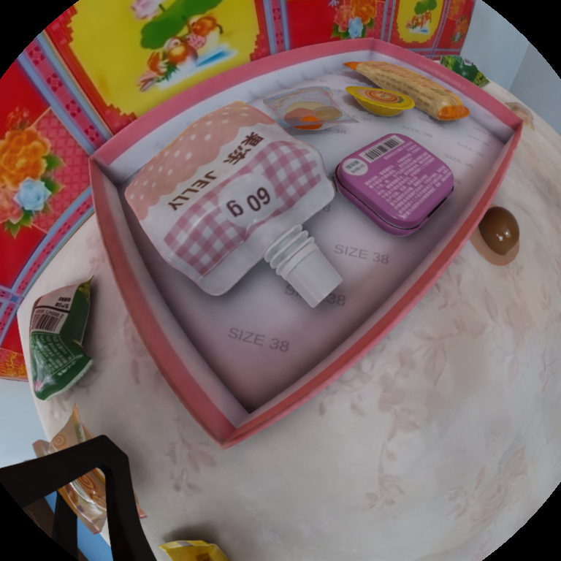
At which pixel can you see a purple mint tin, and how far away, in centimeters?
(369, 177), 9.3 centimeters

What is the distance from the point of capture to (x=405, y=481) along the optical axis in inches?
2.50

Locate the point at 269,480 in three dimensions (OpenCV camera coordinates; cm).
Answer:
(-0.4, 7.9, 7.1)

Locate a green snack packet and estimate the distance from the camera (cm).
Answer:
(65, 361), 7.7 cm

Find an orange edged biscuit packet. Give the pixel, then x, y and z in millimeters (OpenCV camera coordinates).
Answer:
(383, 71), at (83, -168, 126)

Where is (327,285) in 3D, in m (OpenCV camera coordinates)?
(0.016, 0.002, 0.078)

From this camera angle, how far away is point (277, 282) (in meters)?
0.096

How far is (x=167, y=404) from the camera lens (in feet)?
0.281

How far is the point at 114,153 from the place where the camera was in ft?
0.369

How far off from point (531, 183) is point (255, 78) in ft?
0.790

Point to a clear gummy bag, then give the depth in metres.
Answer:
(320, 113), 0.111 metres

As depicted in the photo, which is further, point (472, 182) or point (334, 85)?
point (334, 85)

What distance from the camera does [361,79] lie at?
0.155 m

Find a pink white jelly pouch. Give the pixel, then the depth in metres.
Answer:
(218, 232), 0.083 metres

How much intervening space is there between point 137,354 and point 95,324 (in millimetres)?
37

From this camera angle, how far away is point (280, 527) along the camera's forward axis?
0.202 ft

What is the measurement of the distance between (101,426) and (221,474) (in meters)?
0.067

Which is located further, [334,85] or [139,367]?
[334,85]

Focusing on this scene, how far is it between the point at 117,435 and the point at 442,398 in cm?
14.9

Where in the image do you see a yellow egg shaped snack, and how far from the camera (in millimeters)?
(382, 104), 115 millimeters

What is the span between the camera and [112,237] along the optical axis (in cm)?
8.6

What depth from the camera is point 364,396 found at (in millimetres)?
80
